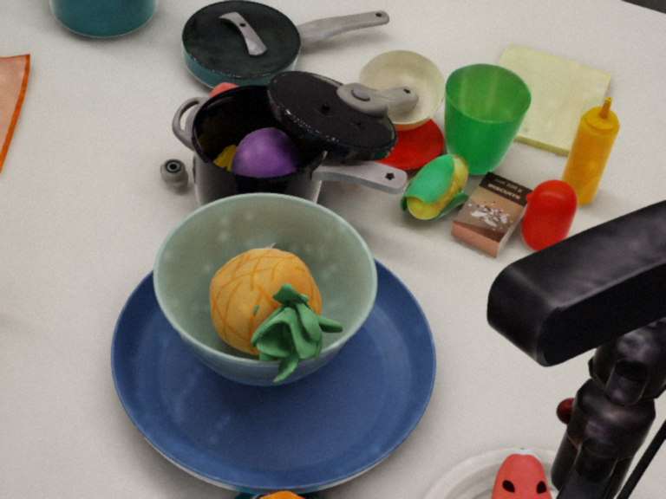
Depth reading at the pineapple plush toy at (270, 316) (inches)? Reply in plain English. From the lens, the pineapple plush toy at (270, 316) is about 37.2 inches away.
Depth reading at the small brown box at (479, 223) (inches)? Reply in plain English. From the lens, the small brown box at (479, 223) is about 45.1 inches away.
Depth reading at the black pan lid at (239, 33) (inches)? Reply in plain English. From the lens, the black pan lid at (239, 33) is about 49.9 inches away.
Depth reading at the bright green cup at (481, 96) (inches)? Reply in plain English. From the lens, the bright green cup at (481, 96) is about 47.7 inches away.
